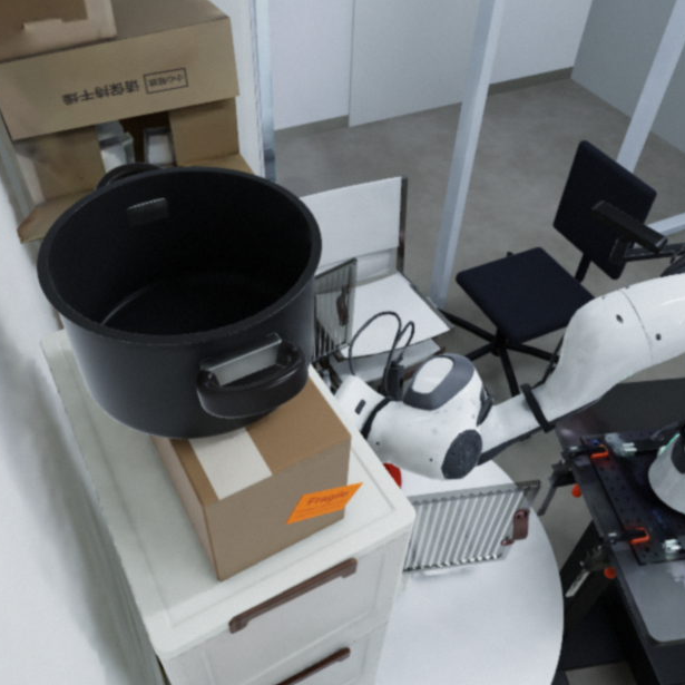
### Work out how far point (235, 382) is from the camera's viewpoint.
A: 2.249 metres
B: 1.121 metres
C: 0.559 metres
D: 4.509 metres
C: 0.559 metres

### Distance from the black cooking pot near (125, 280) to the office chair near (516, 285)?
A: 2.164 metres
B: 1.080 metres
A: 2.164 metres

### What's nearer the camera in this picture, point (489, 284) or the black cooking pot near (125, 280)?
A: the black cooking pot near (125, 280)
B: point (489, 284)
A: the black cooking pot near (125, 280)

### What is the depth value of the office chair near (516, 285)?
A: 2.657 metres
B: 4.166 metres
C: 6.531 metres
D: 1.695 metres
A: 2.657 metres

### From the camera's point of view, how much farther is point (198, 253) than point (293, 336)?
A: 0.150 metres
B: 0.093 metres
A: 0.150 metres

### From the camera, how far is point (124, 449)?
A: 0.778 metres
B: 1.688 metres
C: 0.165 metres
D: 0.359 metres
A: 0.778 metres

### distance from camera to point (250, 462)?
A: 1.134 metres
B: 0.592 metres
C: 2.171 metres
B: 0.592 metres

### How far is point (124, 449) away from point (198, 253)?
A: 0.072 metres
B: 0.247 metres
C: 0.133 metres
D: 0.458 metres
B: 0.247 metres

